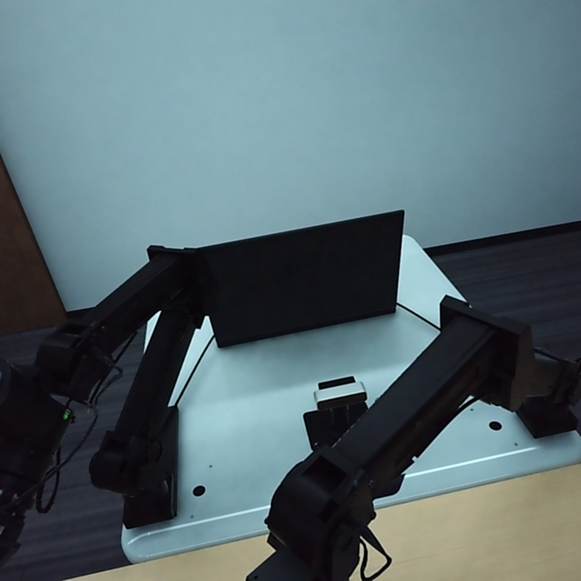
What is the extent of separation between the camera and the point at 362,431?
0.418m

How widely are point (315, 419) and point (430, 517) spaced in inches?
9.59

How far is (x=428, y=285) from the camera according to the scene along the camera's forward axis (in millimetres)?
1199

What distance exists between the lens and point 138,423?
2.315 feet

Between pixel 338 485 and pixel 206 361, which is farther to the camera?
pixel 206 361

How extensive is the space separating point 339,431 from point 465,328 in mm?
416

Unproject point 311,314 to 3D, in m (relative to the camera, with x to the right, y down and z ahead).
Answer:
(0.043, 0.049, 1.075)

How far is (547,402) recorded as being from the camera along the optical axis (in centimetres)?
76.8

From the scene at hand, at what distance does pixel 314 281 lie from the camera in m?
1.011

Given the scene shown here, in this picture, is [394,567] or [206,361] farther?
[206,361]

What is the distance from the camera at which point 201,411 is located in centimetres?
94.6

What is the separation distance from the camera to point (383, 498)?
757mm

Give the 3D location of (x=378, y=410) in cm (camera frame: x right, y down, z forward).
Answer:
(7.1, 9.7, 43.0)

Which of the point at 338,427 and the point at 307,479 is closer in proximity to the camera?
the point at 307,479

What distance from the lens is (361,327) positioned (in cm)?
109.6

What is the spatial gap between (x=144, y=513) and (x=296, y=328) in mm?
476

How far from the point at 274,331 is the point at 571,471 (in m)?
0.574

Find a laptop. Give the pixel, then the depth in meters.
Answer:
[340,276], 1.015 meters
